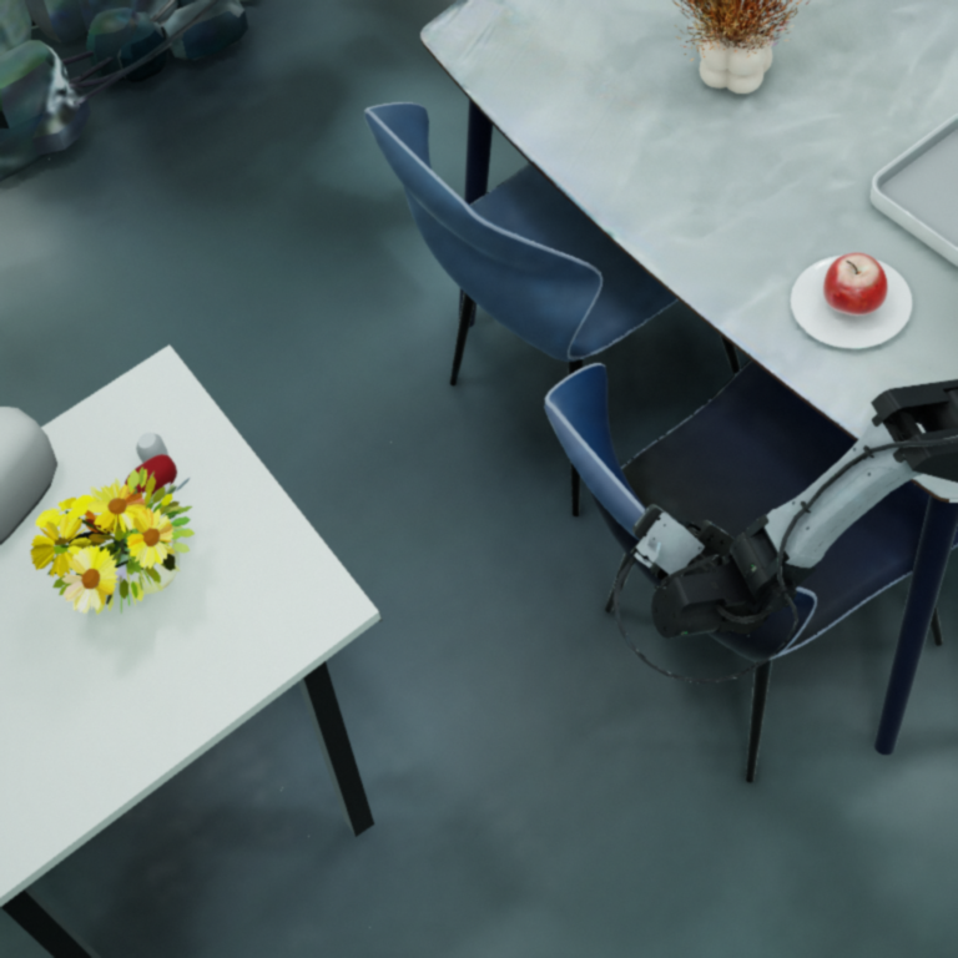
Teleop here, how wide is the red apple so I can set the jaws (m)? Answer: 0.08
